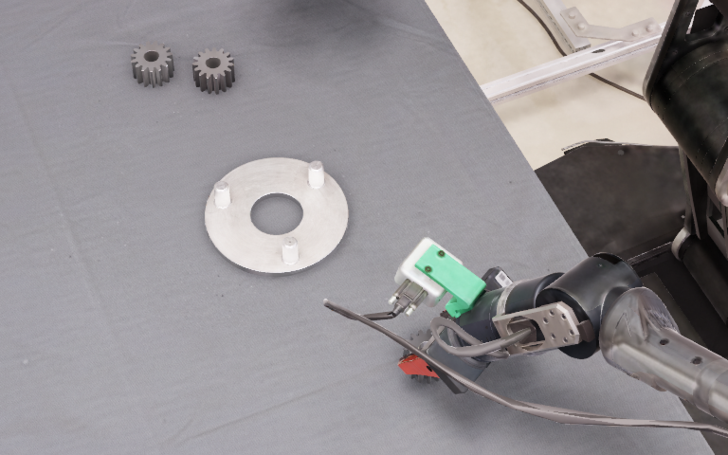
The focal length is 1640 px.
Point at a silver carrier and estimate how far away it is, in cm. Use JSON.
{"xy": [242, 199], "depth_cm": 157.8}
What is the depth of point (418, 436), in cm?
143.7
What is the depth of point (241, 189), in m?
1.585
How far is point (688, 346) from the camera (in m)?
1.178
